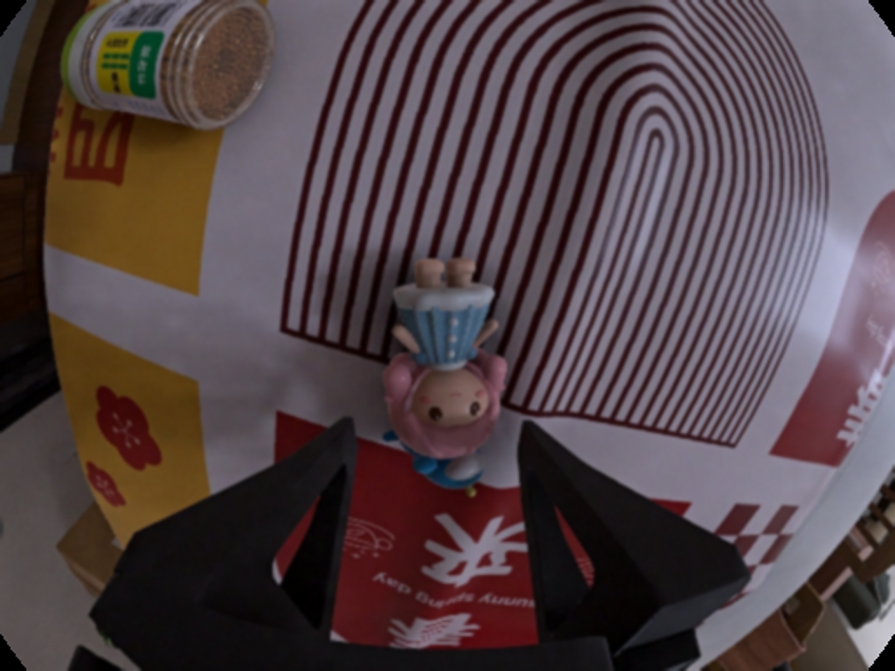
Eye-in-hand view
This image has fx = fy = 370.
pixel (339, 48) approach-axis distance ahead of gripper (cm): 3.6
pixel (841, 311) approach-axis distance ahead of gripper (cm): 2.2
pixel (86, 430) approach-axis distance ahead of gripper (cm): 1.8
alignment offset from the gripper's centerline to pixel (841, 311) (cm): right: 21.3 and up: 3.7
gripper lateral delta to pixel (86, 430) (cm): left: 22.1
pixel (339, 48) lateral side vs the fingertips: left
